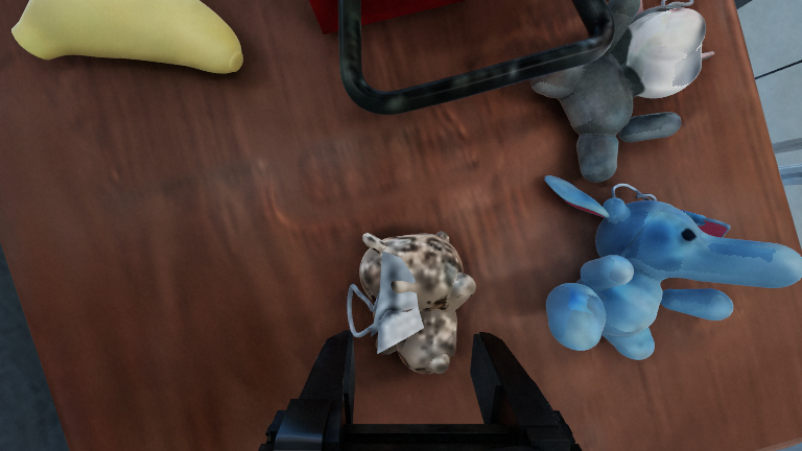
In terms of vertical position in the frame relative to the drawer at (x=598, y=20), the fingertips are further down.
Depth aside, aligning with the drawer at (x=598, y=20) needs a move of 6.4 centimeters right and 13.1 centimeters up.
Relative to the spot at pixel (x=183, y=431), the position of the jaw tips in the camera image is higher.
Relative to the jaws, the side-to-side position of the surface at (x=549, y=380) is 7.1 centimeters right.
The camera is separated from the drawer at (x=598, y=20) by 10.6 centimeters.
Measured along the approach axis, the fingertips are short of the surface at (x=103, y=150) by 4.7 centimeters.
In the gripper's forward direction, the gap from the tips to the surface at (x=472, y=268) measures 2.8 centimeters.
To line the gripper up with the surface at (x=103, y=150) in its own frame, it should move 15.7 centimeters left and 8.3 centimeters up.
